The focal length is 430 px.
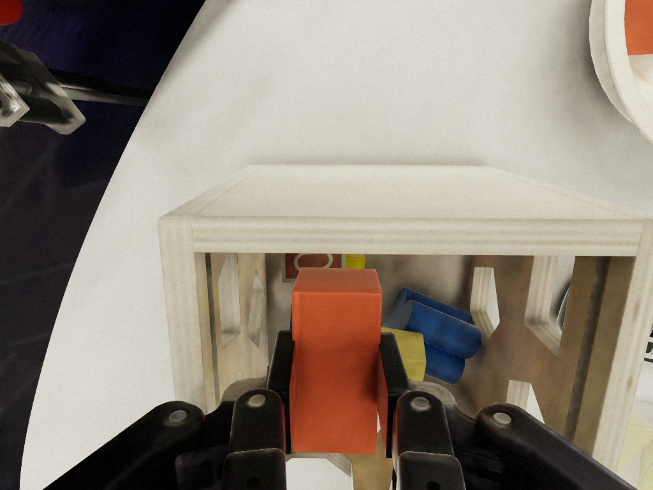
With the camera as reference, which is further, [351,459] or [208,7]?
[208,7]

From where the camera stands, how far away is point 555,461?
0.088 m

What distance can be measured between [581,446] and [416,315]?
9.6cm

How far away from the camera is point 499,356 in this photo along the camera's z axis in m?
0.207

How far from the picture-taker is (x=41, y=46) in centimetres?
92.5

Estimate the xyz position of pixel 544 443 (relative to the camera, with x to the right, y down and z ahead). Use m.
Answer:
(0.047, 0.043, 0.094)

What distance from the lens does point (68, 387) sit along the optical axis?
0.961 ft

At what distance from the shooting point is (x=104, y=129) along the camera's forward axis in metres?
0.972

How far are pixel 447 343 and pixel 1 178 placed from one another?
1150mm

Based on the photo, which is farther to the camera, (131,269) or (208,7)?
(131,269)

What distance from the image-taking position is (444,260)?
0.252 metres

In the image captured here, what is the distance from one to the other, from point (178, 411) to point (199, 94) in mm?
188

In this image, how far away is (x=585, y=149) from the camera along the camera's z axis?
24.7 cm

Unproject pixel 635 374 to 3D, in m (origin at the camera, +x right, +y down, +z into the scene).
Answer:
(0.091, 0.038, 0.127)

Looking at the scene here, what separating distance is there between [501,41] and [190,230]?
205mm

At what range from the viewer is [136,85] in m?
0.946

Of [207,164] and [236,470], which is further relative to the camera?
[207,164]
